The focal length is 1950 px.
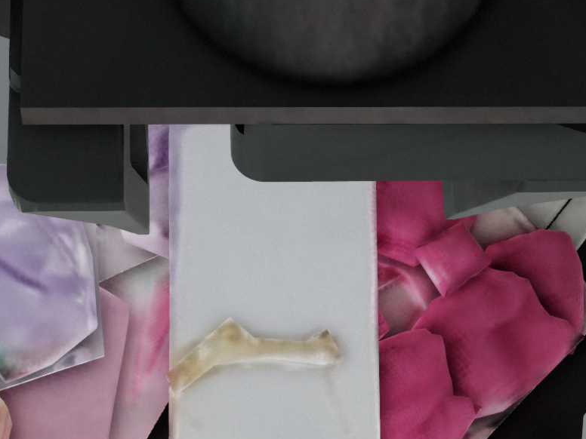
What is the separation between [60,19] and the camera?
32.2cm

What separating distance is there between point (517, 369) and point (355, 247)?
53 millimetres

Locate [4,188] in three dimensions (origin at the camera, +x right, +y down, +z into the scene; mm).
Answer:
(-73, -8, 493)

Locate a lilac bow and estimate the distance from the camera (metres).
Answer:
(38, 292), 0.473 metres

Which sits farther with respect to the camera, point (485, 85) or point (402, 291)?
point (402, 291)

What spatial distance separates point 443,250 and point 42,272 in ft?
0.338

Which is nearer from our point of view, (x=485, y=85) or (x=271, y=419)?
(x=485, y=85)

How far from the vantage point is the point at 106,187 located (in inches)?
13.45

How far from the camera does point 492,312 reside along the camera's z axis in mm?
494

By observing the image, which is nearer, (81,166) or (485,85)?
(485,85)

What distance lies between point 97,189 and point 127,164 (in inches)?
0.56

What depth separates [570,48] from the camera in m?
0.325

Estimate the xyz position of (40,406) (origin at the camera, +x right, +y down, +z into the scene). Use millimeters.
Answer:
(-61, 46, 476)

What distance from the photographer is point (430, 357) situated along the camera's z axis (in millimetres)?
481

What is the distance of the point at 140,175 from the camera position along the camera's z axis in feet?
1.337

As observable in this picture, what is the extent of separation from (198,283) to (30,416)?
0.052m

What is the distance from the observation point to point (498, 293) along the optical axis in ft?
1.630

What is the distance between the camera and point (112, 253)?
19.97 inches
